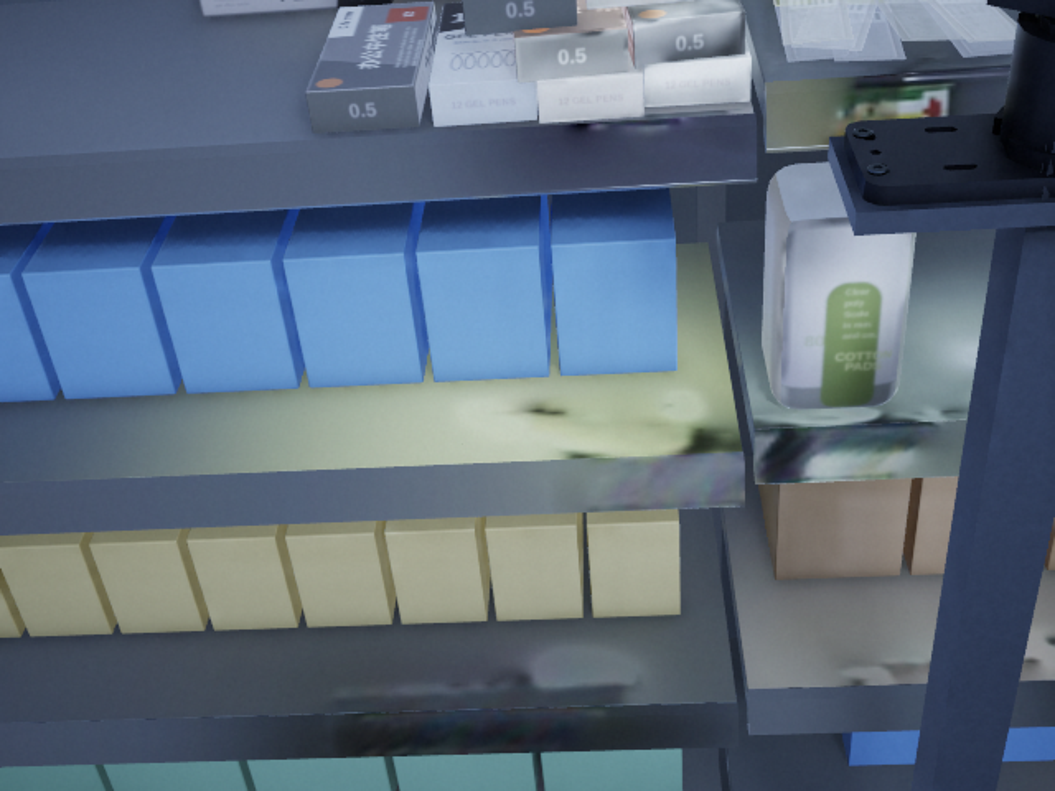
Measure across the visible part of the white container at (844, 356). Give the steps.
Actual size ≈ 10.0 cm
Opposite edges: (763, 284), (909, 289)
Apparent size = √((909 - 763)² + (289 - 284)²) = 146 px
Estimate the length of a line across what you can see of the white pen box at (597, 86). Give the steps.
Actual size ≈ 6.2 cm
Opposite edges: (537, 92), (642, 83)
Apparent size = √((642 - 537)² + (92 - 83)²) = 105 px
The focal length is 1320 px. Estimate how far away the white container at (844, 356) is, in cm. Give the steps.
Distance from the camera = focal length × actual size / apparent size = 1320 × 10.0 / 146 = 90.4 cm
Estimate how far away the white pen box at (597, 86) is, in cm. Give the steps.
Distance from the camera = focal length × actual size / apparent size = 1320 × 6.2 / 105 = 77.9 cm
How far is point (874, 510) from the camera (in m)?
1.114
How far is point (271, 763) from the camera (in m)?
1.306
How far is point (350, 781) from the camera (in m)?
1.319
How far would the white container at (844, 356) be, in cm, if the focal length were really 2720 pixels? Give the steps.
Distance from the camera = focal length × actual size / apparent size = 2720 × 10.0 / 146 = 186.3 cm
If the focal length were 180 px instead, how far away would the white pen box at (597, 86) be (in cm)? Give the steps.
Distance from the camera = focal length × actual size / apparent size = 180 × 6.2 / 105 = 10.6 cm
